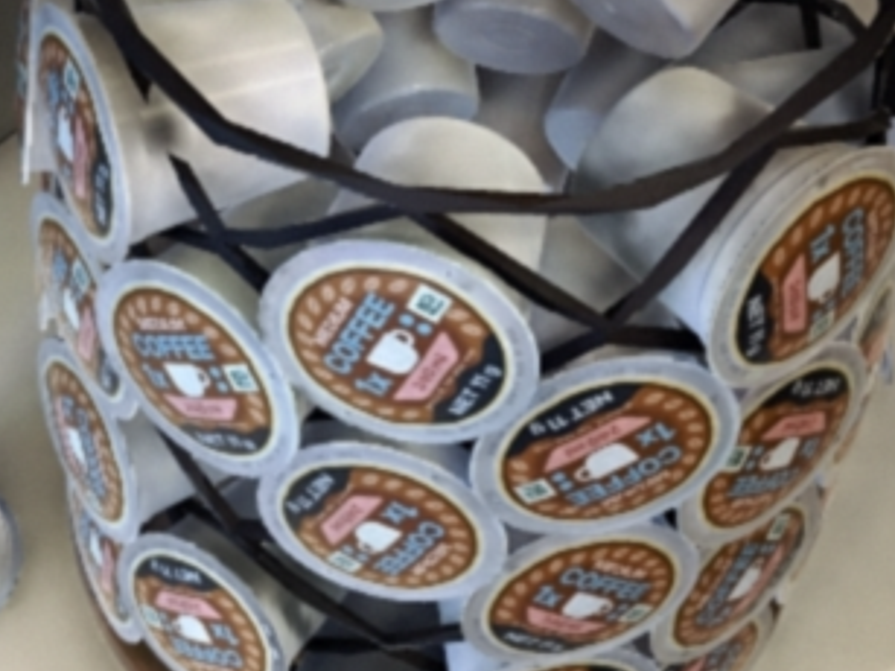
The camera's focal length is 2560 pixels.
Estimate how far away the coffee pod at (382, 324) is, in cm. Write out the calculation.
Actual span ≈ 5.1 cm
Endpoints: (285, 262), (521, 413)
Apparent span = √((521 − 285)² + (413 − 262)²) = 280 px
Distance from the camera = focal length × actual span ÷ apparent span = 2560 × 5.1 ÷ 280 = 46.6 cm
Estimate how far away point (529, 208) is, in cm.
42.9
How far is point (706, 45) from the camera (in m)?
0.58
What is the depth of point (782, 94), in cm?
53.1
